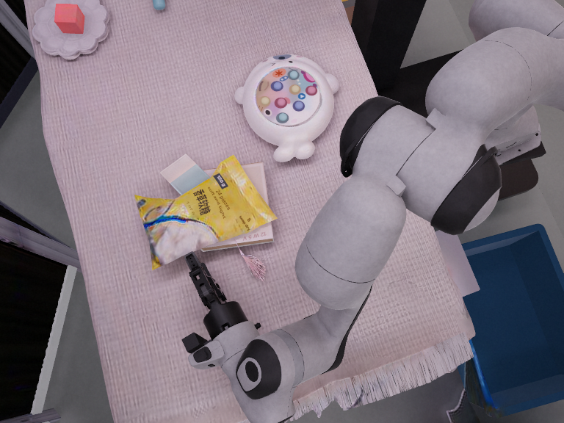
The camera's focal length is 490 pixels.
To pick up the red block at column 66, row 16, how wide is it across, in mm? 67 millimetres.
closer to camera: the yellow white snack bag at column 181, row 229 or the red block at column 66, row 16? The yellow white snack bag.
